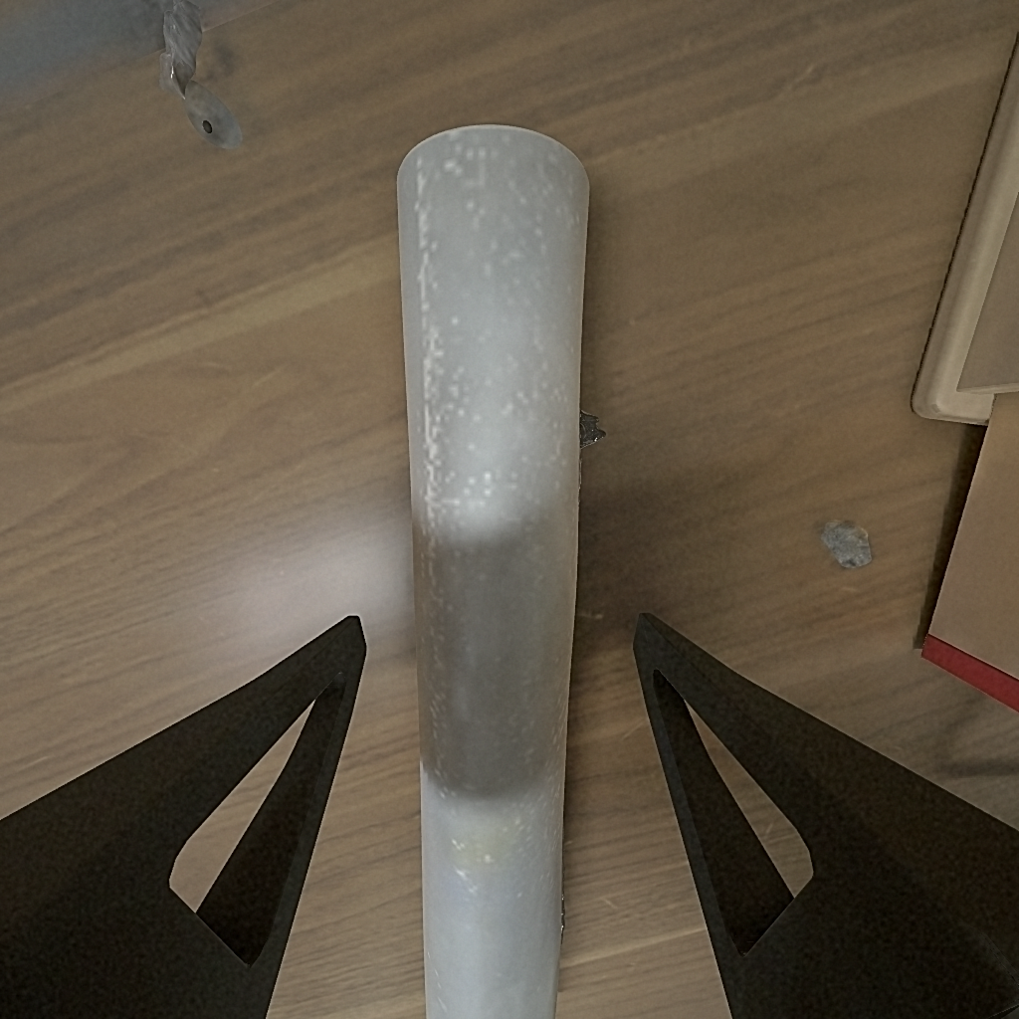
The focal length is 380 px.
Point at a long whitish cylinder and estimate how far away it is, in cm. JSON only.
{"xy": [504, 660], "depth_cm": 8.8}
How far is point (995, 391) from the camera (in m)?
0.11
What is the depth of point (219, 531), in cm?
12.8
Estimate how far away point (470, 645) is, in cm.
8.8
